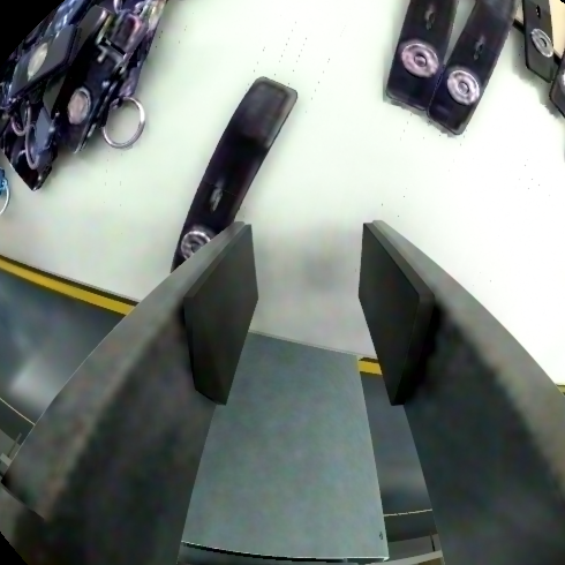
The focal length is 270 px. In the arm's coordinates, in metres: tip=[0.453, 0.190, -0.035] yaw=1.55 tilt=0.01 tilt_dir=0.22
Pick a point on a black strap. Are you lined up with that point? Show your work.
Black strap: at (240, 135)
Spot straight below the gripper: (308, 243)
Gap right in the picture ≈ -0.025 m
Gap up in the picture ≈ 0.045 m
Picture right, in the arm's axes = (cos(yaw), sin(yaw)) = (cos(1.55), sin(1.55)) = (0.021, 1.000)
Picture up, in the arm's axes = (-sin(yaw), cos(yaw)) = (-1.000, 0.021)
Move = gap right * picture right + gap up * picture up = -0.025 * (0.021, 1.000) + 0.045 * (-1.000, 0.021) = (-0.046, -0.024) m
New position = tip + move = (0.453, 0.190) + (-0.046, -0.024) = (0.407, 0.166) m
Length of the move = sqrt((-0.046)^2 + (-0.024)^2) = 0.052 m
Lined up (within 0.02 m)? 0.052 >= 0.02, so no
